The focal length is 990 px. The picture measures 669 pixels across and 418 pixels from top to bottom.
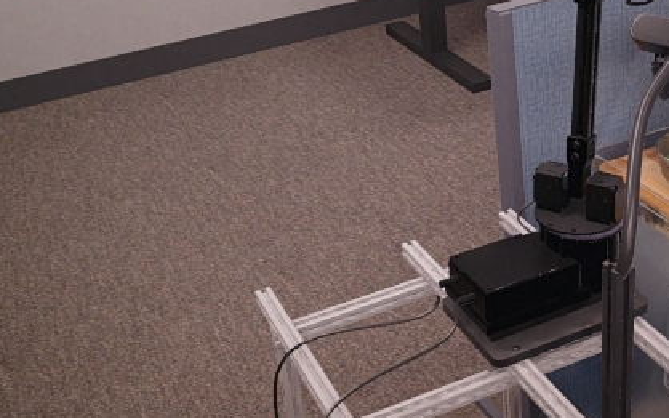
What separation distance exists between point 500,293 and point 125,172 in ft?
6.195

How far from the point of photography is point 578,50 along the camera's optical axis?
1014 millimetres

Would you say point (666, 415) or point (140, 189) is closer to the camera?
point (666, 415)

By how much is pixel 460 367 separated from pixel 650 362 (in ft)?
1.611

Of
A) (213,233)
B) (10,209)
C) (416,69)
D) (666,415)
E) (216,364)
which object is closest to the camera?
(666,415)

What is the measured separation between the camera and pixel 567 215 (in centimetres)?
109.1

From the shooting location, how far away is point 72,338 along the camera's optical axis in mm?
2112

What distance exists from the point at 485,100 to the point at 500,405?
1328mm

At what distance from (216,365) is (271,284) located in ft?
0.921

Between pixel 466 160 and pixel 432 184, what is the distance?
149 millimetres

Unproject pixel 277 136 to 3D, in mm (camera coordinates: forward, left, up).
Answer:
(2848, 162, 207)

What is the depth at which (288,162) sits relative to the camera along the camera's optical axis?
269.9 cm

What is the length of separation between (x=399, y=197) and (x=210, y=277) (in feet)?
1.703

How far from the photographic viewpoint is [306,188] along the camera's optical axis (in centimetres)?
256.1

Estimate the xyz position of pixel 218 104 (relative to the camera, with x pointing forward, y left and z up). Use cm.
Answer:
(309.9, 36.0, 32.4)

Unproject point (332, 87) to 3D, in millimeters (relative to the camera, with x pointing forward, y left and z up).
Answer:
(3119, 8, 384)

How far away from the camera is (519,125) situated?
4.461ft

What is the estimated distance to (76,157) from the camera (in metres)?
2.882

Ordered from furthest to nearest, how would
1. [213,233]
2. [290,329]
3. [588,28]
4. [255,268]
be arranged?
[213,233] → [255,268] → [290,329] → [588,28]

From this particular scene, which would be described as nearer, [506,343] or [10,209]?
[506,343]

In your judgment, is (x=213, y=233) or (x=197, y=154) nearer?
(x=213, y=233)

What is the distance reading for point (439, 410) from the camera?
105.5 cm

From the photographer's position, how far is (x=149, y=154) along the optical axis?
9.330 ft
